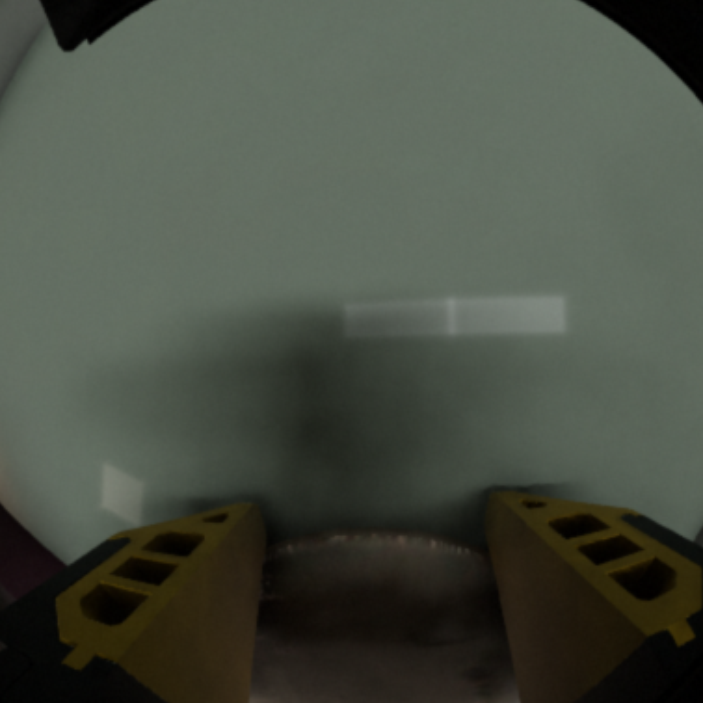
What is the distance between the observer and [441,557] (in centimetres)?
8.2

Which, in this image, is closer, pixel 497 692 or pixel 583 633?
pixel 583 633

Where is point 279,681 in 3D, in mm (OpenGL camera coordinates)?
(-23, -99, -80)

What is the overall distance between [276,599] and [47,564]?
4.12 inches

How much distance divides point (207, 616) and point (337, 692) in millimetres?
63

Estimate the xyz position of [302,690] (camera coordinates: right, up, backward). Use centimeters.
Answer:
(-1.7, -10.3, -8.0)

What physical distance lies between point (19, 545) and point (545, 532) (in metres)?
0.182

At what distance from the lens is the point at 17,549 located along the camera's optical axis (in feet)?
0.303

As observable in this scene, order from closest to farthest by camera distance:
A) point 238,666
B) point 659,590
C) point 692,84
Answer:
point 692,84
point 659,590
point 238,666

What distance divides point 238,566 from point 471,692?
8.2cm

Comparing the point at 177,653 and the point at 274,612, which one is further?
the point at 274,612

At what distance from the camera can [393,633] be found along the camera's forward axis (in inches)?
3.05

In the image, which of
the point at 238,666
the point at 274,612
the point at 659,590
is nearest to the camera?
the point at 659,590

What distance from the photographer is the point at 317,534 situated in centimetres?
9.1

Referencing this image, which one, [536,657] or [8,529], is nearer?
[536,657]

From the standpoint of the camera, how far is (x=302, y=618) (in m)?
0.080

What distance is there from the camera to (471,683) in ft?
0.248

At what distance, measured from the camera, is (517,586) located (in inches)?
2.59

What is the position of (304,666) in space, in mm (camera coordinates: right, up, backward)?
(-15, -90, -80)

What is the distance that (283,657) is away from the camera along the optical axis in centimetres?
8.0

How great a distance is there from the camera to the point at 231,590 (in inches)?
2.59

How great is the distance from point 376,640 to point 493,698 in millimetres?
50
